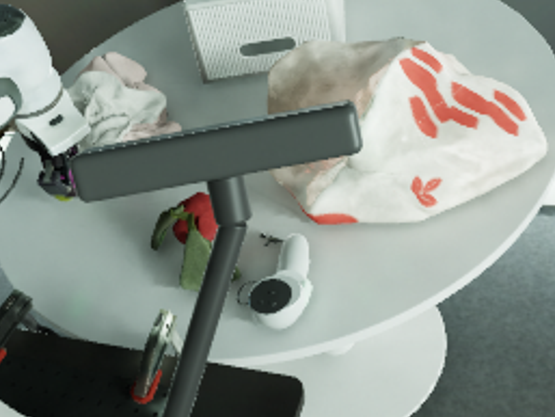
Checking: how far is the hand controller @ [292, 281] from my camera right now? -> ~1.00 metres
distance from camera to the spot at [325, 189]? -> ~1.06 metres
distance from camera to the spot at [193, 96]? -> ~1.42 metres
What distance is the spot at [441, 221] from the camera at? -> ~1.06 metres
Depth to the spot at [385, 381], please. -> ~1.72 metres
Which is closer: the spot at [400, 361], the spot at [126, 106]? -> the spot at [126, 106]
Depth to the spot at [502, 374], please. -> ~1.68 metres
